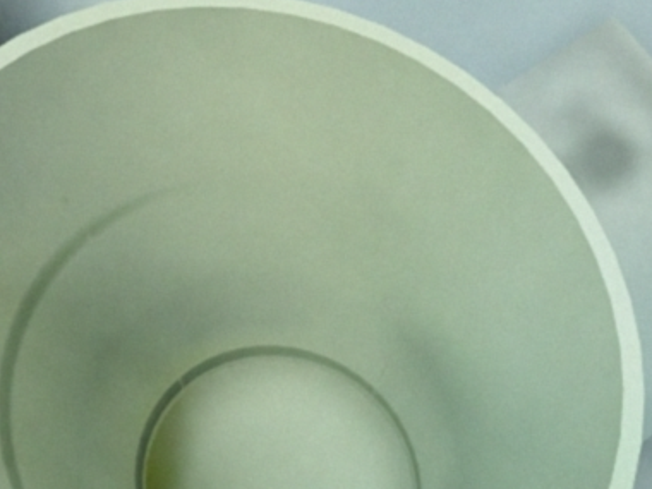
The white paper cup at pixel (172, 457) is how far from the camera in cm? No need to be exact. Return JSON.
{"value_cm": 15}

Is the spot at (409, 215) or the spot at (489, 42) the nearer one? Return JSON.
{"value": "spot at (409, 215)"}

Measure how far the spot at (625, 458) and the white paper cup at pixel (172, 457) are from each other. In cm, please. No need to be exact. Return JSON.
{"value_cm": 10}

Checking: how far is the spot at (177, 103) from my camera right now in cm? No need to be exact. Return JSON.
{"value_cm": 10}

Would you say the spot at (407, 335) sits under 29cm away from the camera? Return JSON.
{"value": true}

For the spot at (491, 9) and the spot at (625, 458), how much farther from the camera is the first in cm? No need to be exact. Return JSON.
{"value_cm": 15}

